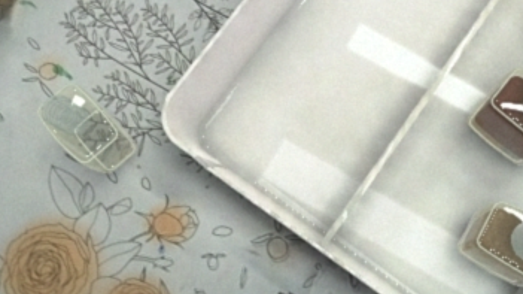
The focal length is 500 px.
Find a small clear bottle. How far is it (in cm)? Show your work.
Location: (87, 118)
Edges: (67, 150), (107, 110)
Span in the image = sqrt((107 - 67)**2 + (150 - 110)**2) = 57 px
Actual span ~ 2.1 cm
Depth = focal length * actual span / span in the image = 500 * 2.1 / 57 = 18.4 cm
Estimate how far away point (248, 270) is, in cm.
21.3
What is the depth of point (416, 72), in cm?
22.7
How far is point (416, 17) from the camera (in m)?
0.231
